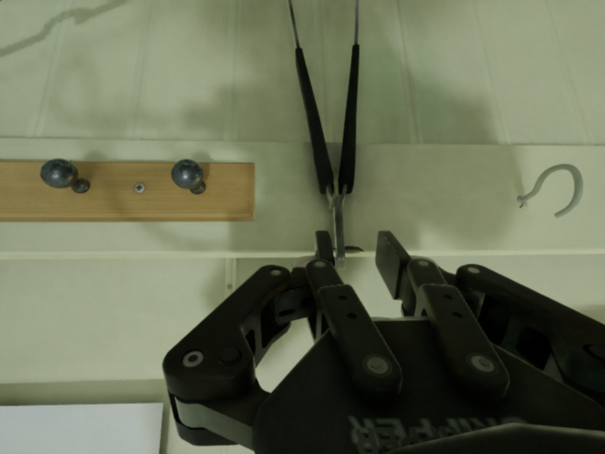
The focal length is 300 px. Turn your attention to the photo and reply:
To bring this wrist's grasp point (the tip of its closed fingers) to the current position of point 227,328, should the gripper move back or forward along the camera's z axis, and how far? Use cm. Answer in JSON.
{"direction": "back", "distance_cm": 8.3}

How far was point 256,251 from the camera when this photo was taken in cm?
21.7

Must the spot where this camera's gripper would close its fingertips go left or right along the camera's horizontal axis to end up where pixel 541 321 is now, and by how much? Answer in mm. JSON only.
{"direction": "right", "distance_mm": 50}

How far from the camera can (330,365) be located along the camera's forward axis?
80mm

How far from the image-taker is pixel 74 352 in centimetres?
21.3

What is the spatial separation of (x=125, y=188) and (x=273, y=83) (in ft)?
0.535

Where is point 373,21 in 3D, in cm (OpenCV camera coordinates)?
(7.3, -21.3, 30.9)

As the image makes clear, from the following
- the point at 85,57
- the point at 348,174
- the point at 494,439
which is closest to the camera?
the point at 494,439

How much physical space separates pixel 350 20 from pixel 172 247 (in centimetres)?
28.5

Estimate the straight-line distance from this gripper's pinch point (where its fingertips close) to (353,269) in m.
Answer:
0.073

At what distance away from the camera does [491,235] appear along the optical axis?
0.229m

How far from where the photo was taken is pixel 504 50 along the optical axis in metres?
0.308

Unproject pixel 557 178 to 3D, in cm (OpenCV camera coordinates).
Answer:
(21.1, -4.0, 24.6)

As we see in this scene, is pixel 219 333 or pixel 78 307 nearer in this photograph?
pixel 219 333

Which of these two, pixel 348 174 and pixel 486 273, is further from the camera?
pixel 348 174

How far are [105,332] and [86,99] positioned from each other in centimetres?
20.4

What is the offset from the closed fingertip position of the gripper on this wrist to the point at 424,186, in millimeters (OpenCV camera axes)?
(69, -43, 65)

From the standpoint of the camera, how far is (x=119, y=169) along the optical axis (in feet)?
0.699

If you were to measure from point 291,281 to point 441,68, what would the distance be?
292 millimetres

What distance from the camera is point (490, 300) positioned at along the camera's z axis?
0.405ft

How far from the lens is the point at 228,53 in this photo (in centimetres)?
28.8

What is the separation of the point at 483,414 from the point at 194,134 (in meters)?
0.270

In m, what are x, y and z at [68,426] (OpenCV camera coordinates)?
(-0.148, 0.125, 0.187)

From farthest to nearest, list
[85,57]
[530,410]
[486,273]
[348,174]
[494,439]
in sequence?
[85,57] > [348,174] > [486,273] > [530,410] > [494,439]

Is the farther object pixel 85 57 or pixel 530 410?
pixel 85 57

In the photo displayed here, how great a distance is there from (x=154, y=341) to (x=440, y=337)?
0.206 metres

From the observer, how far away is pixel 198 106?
27.1cm
